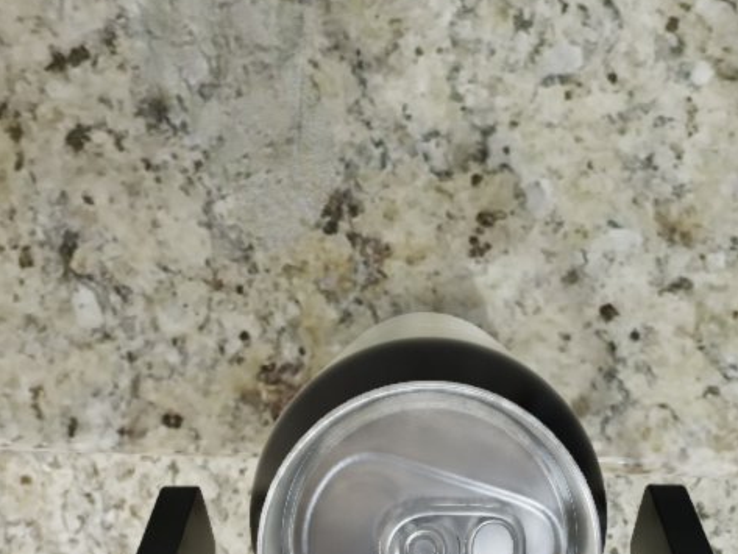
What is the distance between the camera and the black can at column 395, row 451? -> 10.5cm
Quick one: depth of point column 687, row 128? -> 21.8cm
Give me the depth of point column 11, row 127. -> 23.7cm
